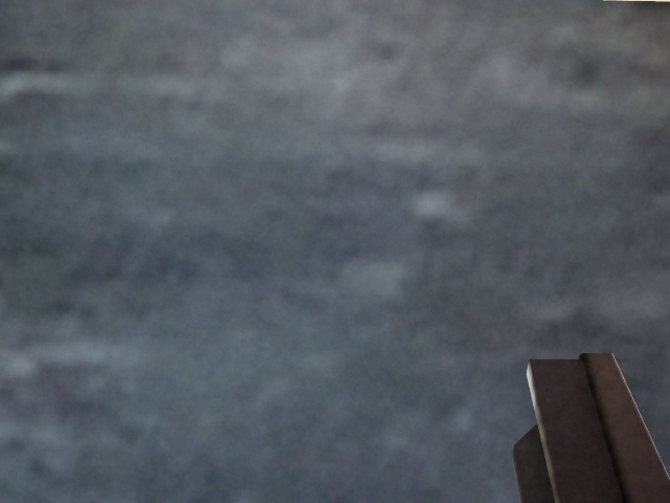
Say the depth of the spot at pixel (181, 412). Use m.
0.253
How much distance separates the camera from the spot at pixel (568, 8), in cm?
26.0
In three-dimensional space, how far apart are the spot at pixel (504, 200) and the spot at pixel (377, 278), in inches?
1.6
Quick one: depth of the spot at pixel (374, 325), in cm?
25.6
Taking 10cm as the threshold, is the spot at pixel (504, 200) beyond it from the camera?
yep
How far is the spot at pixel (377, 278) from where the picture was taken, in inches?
10.1
